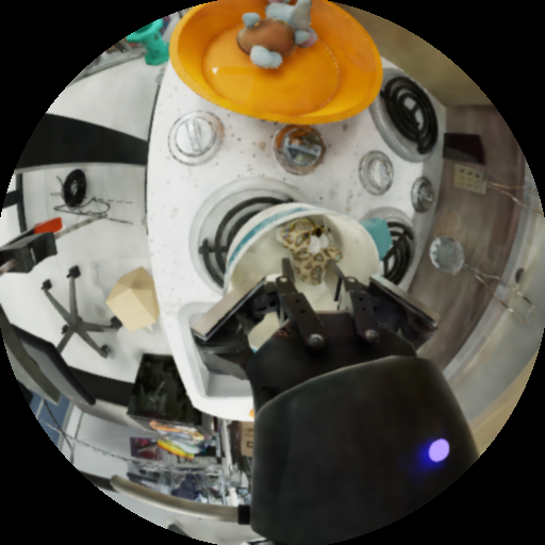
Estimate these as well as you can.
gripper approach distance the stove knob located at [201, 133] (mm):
9
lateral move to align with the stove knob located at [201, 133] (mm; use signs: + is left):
89
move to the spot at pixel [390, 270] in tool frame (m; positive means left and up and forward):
[-0.130, -0.030, 0.050]
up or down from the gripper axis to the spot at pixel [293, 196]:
up
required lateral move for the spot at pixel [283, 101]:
left
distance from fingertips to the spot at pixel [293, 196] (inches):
2.5
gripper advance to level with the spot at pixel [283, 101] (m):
0.014
